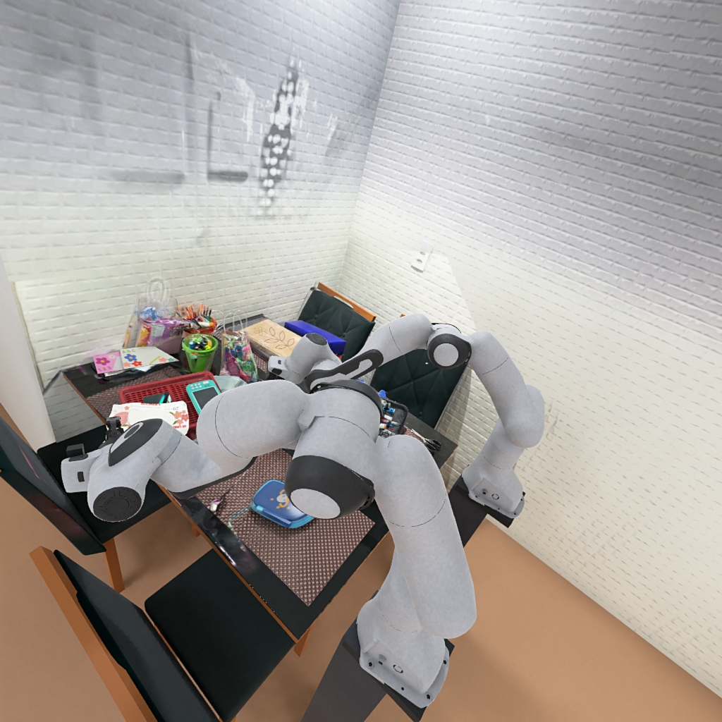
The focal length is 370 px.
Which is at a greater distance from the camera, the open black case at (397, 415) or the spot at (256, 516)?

The open black case at (397, 415).

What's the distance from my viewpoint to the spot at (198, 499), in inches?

~41.4 inches.

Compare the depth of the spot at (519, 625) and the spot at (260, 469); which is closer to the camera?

The spot at (260, 469).

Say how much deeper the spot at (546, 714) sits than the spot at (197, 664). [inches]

~18.9 inches.

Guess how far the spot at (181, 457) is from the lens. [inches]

~27.5 inches.

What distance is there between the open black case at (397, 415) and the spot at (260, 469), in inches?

~22.1 inches.

